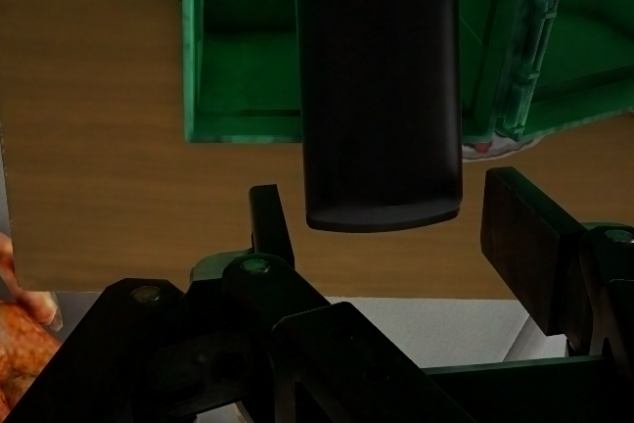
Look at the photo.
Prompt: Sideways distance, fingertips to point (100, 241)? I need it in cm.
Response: 8.0 cm left

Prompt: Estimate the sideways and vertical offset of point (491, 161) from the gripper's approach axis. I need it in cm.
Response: 5.8 cm right; 1.8 cm down

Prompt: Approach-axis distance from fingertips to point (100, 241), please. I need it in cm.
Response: 8.2 cm

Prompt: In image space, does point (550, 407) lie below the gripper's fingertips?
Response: yes

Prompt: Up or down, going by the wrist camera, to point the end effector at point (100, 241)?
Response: down

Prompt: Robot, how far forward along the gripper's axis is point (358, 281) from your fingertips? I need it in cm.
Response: 8.7 cm

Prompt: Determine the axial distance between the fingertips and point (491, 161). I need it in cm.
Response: 8.0 cm

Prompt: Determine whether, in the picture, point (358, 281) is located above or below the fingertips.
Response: below

